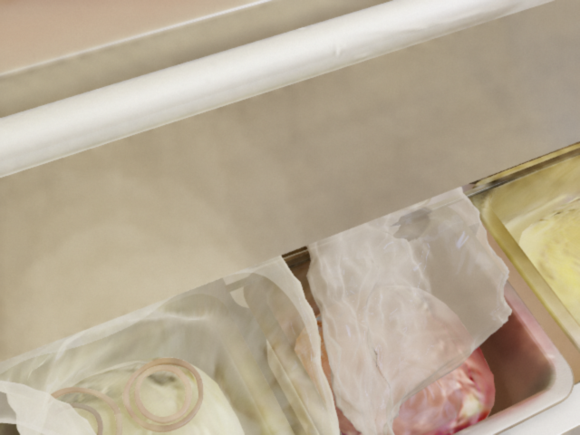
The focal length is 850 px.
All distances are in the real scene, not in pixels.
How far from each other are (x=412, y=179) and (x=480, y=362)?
257mm

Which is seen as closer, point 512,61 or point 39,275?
point 39,275

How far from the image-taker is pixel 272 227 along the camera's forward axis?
0.329m

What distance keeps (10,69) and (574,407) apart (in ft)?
1.333

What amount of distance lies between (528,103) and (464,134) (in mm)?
31

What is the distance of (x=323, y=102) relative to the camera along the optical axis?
28.7 cm

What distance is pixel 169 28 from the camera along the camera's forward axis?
0.233 m

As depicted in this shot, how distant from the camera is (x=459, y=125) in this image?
33.7 centimetres

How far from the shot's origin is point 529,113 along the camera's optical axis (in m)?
0.355

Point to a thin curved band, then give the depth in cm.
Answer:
(71, 389), 49.1 cm

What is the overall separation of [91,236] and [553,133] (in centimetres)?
20.9

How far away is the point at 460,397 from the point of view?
0.548 metres

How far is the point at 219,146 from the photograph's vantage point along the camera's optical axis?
10.99 inches

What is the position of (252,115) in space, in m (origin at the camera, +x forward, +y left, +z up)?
(0.275, 0.012, 0.033)

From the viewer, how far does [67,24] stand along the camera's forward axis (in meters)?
0.237

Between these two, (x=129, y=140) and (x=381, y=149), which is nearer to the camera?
(x=129, y=140)

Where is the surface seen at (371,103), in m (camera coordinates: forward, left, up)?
(0.300, -0.028, 0.040)

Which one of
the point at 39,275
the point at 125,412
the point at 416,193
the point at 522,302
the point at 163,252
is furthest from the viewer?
the point at 522,302
